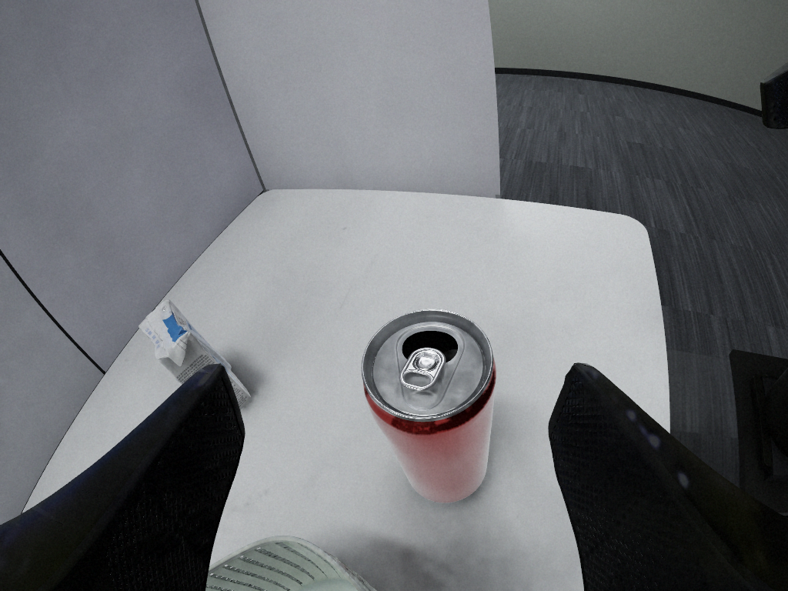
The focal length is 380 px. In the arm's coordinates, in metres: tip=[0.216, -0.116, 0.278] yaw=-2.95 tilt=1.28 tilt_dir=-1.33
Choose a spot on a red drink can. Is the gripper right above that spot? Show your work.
Red drink can: at (427, 393)
Going straight down, the gripper lands at: (446, 529)
Gap right in the picture ≈ 0.002 m
Gap up in the picture ≈ 0.032 m
Picture right, in the arm's axes = (cos(yaw), sin(yaw)) = (cos(-2.95), sin(-2.95)) = (-0.982, -0.190)
Picture up, in the arm's axes = (-sin(yaw), cos(yaw)) = (0.190, -0.982)
Move = gap right × picture right + gap up × picture up = 0.002 × (-0.982, -0.190) + 0.032 × (0.190, -0.982) = (0.004, -0.032) m
Goal = tip + move = (0.216, -0.116) + (0.004, -0.032) = (0.220, -0.148) m
Length of the move = √(0.004² + (-0.032)²) = 0.032 m
Lined up (within 0.02 m)? 0.032 ≥ 0.02, so no
